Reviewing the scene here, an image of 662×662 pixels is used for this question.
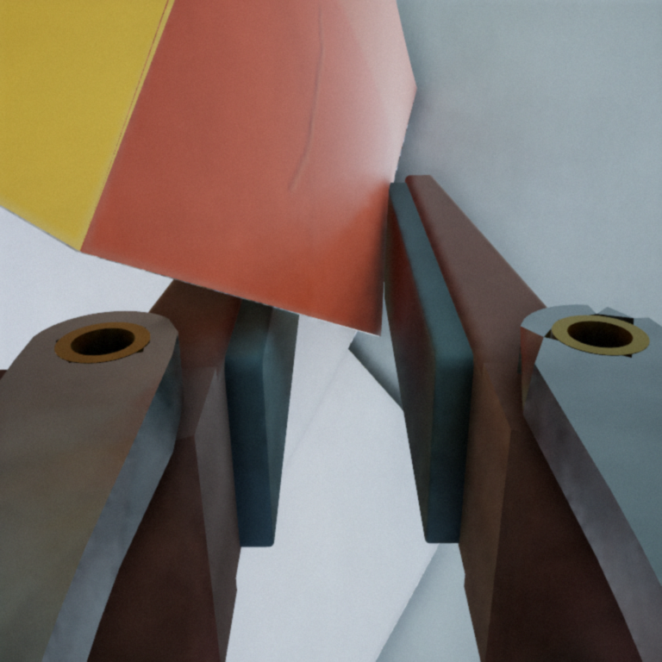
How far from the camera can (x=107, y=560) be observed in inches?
1.23

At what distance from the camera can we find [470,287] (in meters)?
0.067

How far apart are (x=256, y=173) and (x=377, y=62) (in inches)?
1.56

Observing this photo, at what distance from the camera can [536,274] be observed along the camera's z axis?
0.129m

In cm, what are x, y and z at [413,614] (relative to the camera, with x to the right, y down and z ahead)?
(1.7, 5.9, 14.7)

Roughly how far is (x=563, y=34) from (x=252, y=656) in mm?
129

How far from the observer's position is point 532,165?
127 millimetres

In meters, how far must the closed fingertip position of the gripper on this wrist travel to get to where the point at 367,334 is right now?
0.035

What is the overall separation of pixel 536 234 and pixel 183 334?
0.288 ft

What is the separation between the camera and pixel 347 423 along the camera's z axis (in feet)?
0.453

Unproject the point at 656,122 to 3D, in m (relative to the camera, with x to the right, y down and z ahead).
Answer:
(0.055, -0.035, 0.119)

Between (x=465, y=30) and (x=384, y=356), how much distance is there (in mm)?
63

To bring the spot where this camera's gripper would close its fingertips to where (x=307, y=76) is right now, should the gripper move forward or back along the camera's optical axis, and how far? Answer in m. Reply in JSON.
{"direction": "back", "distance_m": 0.051}

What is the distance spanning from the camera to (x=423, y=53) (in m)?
0.132

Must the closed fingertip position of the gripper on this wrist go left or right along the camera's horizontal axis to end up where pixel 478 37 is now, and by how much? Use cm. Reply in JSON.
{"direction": "right", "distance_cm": 2.5}

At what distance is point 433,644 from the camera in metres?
0.146

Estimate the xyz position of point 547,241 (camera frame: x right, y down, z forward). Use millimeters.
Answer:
(39, -16, 128)

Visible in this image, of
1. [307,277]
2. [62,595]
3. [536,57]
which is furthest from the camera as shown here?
[536,57]

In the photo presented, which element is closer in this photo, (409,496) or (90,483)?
(90,483)

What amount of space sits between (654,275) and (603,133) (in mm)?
26

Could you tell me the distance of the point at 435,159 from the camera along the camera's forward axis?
0.133 m

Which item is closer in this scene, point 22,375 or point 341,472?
point 22,375

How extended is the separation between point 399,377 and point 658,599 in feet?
0.207

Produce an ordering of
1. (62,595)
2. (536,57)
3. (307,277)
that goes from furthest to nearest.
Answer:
(536,57) > (307,277) > (62,595)

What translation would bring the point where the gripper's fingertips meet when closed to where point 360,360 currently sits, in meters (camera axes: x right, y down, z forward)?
(0.004, 0.019, 0.033)

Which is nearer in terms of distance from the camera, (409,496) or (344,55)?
(344,55)

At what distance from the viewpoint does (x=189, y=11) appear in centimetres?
4.4
